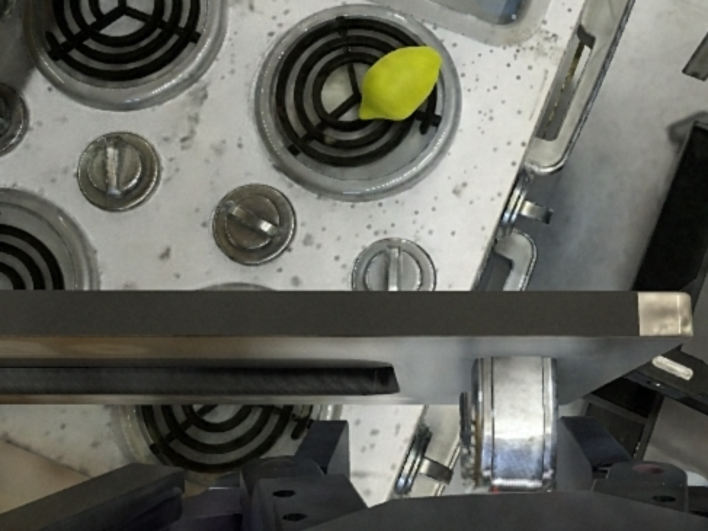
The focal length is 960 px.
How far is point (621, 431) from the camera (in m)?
1.07
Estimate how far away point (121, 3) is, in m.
0.63
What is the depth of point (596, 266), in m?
1.18
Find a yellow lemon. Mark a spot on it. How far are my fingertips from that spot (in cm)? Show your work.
Where the fingertips would meet: pixel (453, 480), depth ≈ 18.7 cm
Yellow lemon: pixel (390, 88), depth ≈ 57.7 cm
Ahead = object depth − fingertip depth = 57.7 − 18.7 = 39.0 cm
Right of the fingertips ≈ -2.7 cm
Down from the fingertips ≈ -14.4 cm
Straight-line distance = √(ahead² + right² + down²) = √(39.0² + (-2.7)² + (-14.4)²) = 41.7 cm
